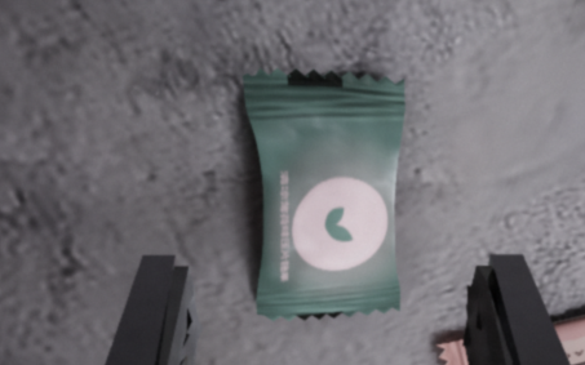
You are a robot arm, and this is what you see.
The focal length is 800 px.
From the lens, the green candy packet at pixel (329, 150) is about 138 millimeters away.
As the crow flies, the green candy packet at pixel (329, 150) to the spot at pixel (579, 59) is 45 millimeters.
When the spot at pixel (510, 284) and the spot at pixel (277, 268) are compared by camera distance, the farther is the spot at pixel (277, 268).
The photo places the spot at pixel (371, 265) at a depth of 149 millimeters.
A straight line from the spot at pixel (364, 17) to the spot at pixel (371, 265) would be 46 millimeters long.
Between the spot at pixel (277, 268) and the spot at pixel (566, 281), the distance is 56 millimeters.
